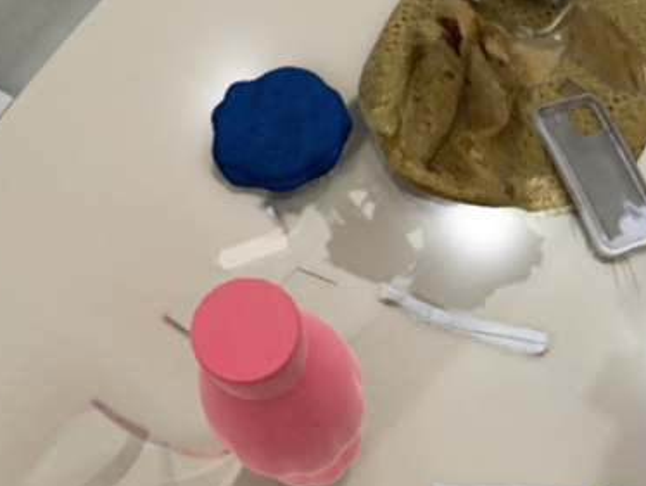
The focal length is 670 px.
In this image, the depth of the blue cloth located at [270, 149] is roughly 0.54 meters.
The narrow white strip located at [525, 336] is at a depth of 0.50 meters.
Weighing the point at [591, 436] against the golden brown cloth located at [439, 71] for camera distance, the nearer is the point at [591, 436].
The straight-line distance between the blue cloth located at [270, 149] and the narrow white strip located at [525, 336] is 0.25 meters.
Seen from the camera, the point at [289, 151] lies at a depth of 0.54 meters.
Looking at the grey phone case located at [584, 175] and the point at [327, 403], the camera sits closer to the point at [327, 403].
